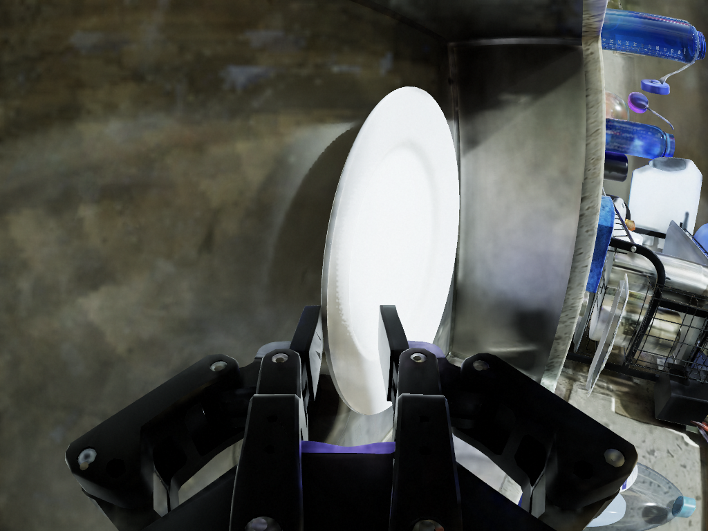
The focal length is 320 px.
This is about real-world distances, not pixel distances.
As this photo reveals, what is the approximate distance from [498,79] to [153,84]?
0.30 meters

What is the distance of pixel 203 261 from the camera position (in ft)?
0.41

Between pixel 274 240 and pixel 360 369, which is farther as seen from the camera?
pixel 360 369

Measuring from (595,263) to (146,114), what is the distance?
40.3 cm

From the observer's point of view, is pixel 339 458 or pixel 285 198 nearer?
pixel 339 458

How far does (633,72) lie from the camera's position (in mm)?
671

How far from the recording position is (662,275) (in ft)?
1.09

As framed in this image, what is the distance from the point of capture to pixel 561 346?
0.32 m

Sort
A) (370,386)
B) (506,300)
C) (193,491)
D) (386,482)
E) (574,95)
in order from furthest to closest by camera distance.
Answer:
(506,300), (574,95), (370,386), (193,491), (386,482)

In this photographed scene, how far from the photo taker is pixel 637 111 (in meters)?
0.53

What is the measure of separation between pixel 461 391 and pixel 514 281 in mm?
291

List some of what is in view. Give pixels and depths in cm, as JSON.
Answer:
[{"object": "white plate", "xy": [416, 228], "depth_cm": 24.8}, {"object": "blue water bottle", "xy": [621, 34], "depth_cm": 34.6}, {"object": "black dish rack", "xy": [690, 337], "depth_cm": 33.7}]

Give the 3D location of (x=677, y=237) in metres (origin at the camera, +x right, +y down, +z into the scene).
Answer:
(0.727, -0.063, 0.466)

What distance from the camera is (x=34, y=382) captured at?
0.07 metres

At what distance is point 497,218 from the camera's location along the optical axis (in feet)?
1.05

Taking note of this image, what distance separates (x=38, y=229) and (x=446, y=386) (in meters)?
0.14

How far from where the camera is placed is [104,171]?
8.4 cm

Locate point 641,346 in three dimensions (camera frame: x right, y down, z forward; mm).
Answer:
(508, 144, 401)
